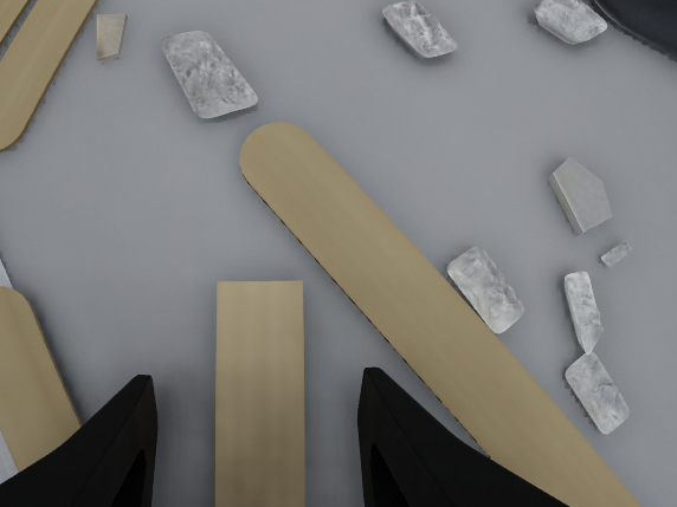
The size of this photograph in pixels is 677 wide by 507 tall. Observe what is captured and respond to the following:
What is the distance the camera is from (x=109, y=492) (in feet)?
0.25

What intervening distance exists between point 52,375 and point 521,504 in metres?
0.10

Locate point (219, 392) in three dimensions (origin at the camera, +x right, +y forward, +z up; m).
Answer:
(-0.025, 0.124, -0.030)

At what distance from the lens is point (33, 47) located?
143 millimetres

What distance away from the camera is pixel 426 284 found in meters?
0.13

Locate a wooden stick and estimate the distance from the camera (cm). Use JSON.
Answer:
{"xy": [478, 398], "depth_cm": 12.7}

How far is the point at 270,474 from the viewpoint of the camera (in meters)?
0.12

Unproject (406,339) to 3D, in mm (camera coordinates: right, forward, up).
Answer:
(15, 129, -19)

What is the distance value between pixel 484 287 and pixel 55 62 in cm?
12.5

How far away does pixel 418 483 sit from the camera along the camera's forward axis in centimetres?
7.6

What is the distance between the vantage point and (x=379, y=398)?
9.7 centimetres

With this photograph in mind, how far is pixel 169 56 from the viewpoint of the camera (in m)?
0.14

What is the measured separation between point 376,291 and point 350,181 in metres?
0.03

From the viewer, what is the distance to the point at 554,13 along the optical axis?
0.15 metres
